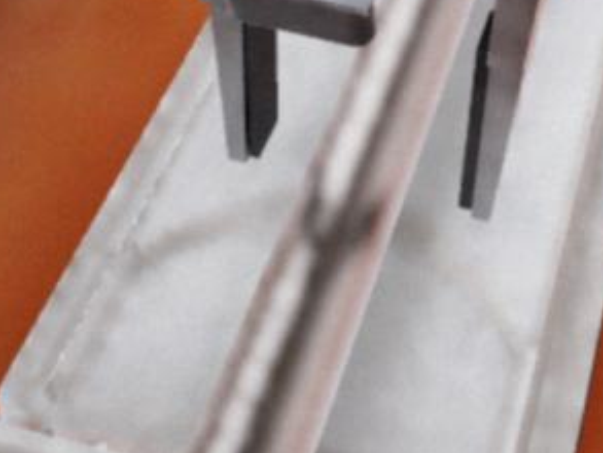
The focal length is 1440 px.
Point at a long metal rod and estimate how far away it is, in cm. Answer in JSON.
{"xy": [307, 295], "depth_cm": 27.6}
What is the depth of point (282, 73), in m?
0.35
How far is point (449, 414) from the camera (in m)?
0.29
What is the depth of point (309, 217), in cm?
29.0
